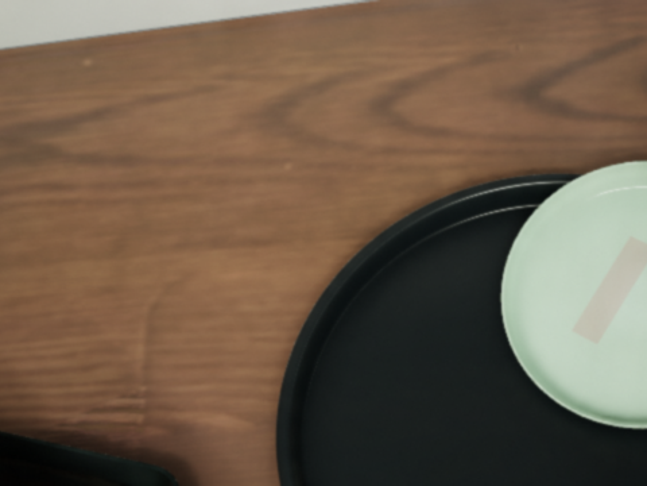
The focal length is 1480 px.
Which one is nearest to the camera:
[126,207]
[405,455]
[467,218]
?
[405,455]

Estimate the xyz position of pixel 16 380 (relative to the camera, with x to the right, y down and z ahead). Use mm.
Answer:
(-225, 100, 1081)

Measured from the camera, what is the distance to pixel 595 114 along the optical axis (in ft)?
3.589

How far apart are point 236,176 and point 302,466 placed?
24.5 cm

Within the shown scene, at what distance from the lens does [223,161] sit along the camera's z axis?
44.80 inches

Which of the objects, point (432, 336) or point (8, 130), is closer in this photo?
point (432, 336)

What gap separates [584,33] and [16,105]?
457 millimetres

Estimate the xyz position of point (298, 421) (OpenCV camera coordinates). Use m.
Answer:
(-0.017, 0.122, 1.011)

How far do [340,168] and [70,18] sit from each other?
10.49 inches

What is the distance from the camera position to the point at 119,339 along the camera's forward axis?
1080 millimetres

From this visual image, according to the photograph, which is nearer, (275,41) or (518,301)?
(518,301)

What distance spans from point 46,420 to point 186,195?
0.201 metres

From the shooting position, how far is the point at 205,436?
3.380ft

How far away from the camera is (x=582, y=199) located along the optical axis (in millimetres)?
1031

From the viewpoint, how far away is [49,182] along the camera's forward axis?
3.805 feet

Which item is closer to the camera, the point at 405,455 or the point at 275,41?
the point at 405,455

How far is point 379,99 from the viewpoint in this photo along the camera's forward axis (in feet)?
3.731

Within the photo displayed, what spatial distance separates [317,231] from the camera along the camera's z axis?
1.092 m

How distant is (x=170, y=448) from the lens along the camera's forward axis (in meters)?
1.031

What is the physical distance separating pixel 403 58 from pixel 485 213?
158mm

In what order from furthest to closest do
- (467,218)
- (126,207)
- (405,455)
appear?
(126,207), (467,218), (405,455)

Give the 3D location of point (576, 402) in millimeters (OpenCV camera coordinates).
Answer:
(167, 106, 979)

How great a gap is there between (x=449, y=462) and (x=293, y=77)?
0.346m
